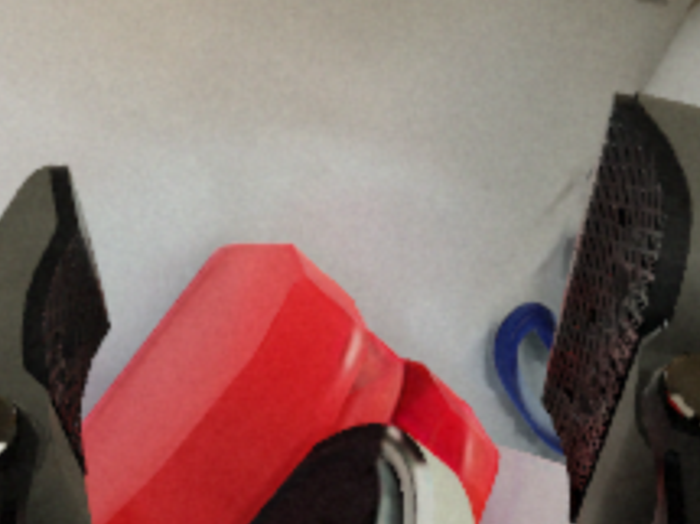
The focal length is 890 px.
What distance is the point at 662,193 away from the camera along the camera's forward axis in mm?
87

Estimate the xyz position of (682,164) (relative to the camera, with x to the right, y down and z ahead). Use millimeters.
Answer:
(33, -10, 89)

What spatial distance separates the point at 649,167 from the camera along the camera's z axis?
0.091m

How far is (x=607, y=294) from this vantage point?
0.354ft

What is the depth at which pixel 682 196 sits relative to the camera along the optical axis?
87 mm

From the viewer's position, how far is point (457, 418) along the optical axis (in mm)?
237

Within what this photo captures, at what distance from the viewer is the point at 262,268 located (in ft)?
0.776

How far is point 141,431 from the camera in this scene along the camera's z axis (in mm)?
224

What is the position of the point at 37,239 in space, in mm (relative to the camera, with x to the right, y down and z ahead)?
(-39, -3, 108)

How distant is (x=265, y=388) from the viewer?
0.206 metres

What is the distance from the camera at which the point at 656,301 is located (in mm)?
86
